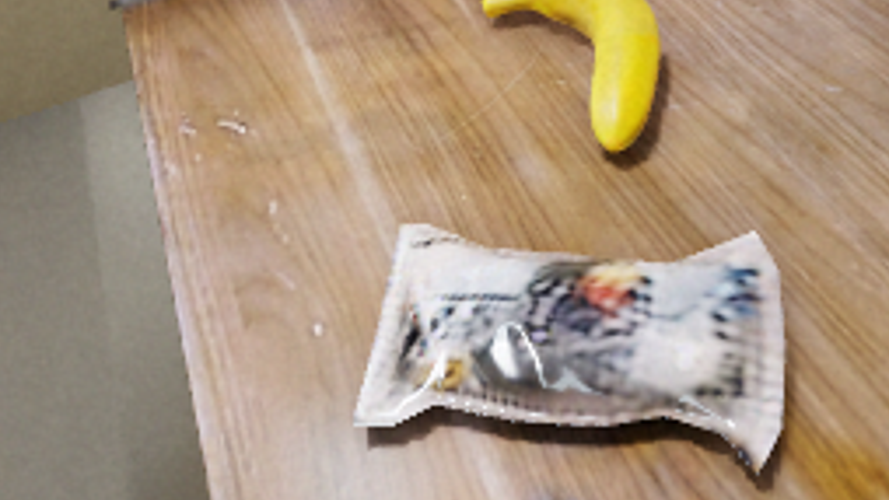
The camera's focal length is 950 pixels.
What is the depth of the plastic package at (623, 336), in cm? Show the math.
Physical size ~ 17.1 cm
Endpoints: (382, 309), (783, 354)
Size in pixels = sqrt((783 - 382)**2 + (354 - 309)**2) = 404 px
Distance = focal length * physical size / size in pixels = 950 * 17.1 / 404 = 40.2 cm
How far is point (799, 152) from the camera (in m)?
0.476
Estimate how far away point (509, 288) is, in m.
0.414
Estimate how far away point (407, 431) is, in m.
0.399
